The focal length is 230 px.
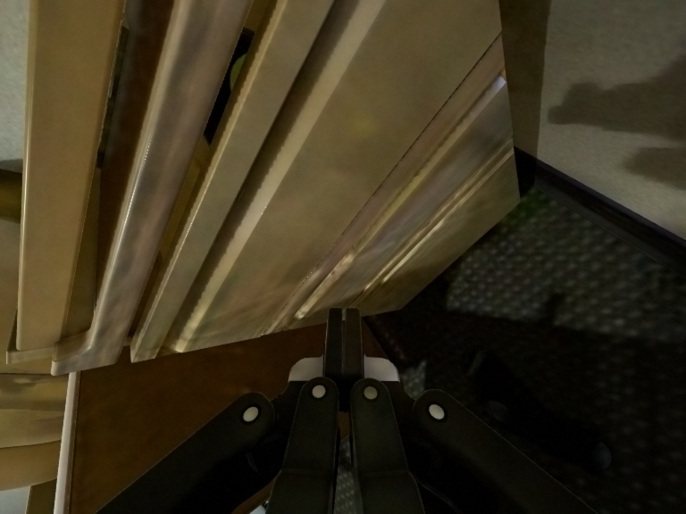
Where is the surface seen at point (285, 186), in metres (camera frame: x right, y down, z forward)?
(-0.040, -0.049, 0.162)

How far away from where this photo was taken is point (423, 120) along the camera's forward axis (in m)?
0.18

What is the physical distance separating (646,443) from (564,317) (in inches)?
9.40

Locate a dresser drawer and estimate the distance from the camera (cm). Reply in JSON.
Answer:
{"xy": [437, 160], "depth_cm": 23.8}

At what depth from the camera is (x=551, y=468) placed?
1.647 feet

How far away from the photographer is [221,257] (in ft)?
0.61

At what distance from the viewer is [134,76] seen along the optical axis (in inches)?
7.29

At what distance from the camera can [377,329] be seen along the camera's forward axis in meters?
0.80

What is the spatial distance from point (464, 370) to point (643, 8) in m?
0.68

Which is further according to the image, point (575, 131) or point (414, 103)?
point (575, 131)

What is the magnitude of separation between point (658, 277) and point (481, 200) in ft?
1.31

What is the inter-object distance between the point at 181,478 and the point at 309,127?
0.519 feet

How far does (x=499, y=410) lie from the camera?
1.831 feet

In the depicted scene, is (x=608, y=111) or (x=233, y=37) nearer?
(x=233, y=37)

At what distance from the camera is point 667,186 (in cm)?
28.5

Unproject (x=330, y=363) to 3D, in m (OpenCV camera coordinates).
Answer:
(-0.004, 0.038, 0.081)

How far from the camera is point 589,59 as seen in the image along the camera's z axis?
23.0cm

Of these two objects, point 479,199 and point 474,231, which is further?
point 474,231

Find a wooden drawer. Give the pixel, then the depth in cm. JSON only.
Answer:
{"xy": [163, 57], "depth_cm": 9.8}
